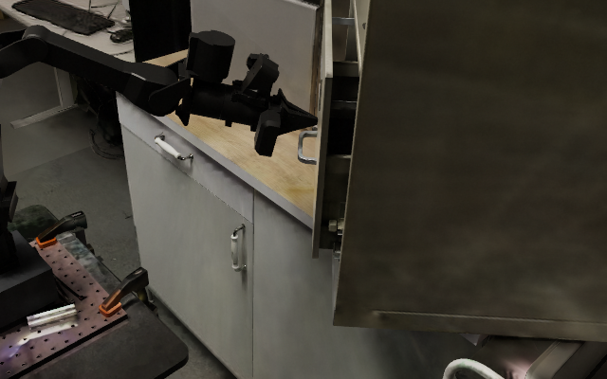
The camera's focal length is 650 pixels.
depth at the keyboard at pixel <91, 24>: 2.6 meters
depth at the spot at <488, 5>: 0.7 meters
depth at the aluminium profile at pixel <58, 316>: 1.1 meters
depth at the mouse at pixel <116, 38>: 2.5 meters
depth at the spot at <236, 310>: 1.7 meters
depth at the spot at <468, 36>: 0.8 meters
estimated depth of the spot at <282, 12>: 1.4 meters
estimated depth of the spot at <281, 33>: 1.4 meters
